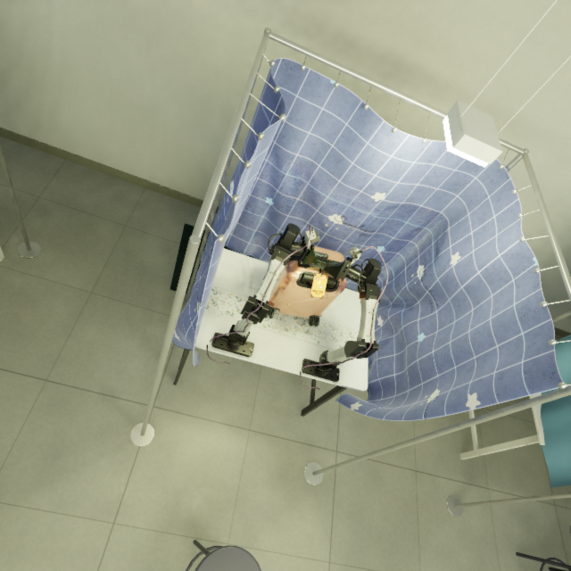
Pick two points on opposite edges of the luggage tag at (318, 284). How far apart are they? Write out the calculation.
True span: about 11.0 cm
Edges: (316, 296), (321, 273)
Apparent span = sqrt((321 - 316)^2 + (296 - 273)^2) = 24 px
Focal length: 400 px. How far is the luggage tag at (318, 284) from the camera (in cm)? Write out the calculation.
Depth = focal length * true span / apparent span = 400 * 11.0 / 24 = 183.3 cm
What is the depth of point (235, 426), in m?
2.462
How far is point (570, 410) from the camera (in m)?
2.207
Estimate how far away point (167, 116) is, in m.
2.618
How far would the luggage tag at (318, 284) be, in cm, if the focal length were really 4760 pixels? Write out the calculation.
Depth = focal length * true span / apparent span = 4760 * 11.0 / 24 = 2181.7 cm
